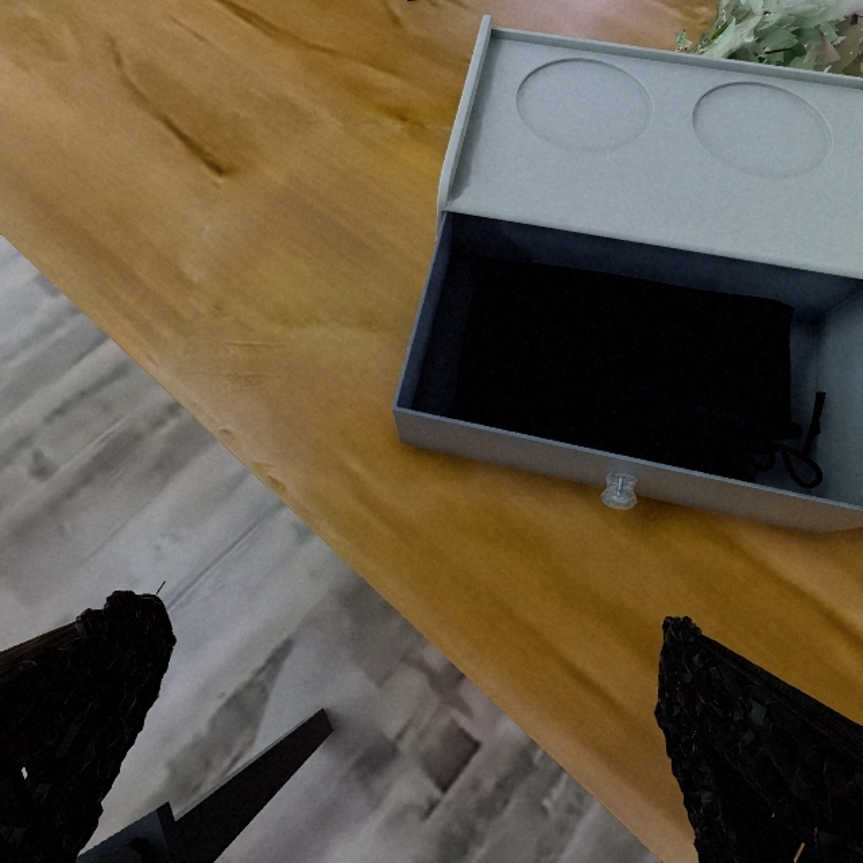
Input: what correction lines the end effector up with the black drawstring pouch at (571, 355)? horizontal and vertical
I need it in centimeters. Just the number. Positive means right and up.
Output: 7.2, 1.2
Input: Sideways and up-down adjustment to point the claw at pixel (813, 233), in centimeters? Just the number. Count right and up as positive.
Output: 19.5, 7.1
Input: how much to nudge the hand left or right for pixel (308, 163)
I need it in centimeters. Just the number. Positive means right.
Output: -9.8
